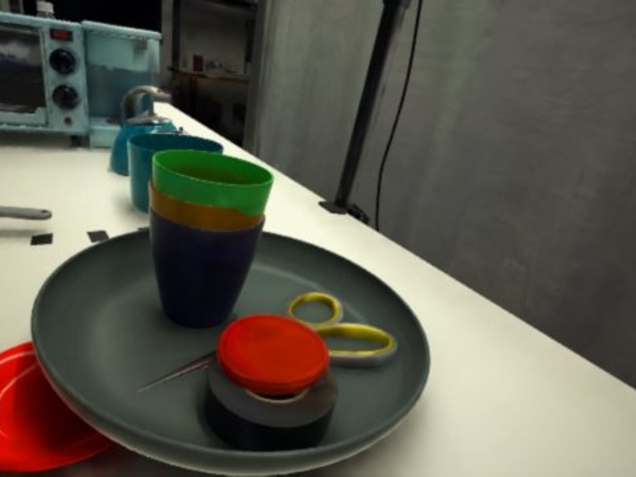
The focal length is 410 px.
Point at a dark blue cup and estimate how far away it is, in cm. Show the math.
Location: (188, 268)
Endpoints: (153, 264), (248, 272)
Apparent span = sqrt((248 - 153)**2 + (272 - 264)**2) = 95 px
Physical span ~ 6.1 cm
Depth = focal length * physical span / apparent span = 410 * 6.1 / 95 = 26.3 cm
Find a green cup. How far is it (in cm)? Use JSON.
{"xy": [233, 174], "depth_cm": 29.8}
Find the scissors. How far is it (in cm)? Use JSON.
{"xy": [351, 330], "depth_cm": 30.6}
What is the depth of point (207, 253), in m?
0.246
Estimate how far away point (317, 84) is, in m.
1.409
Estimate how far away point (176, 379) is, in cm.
23.4
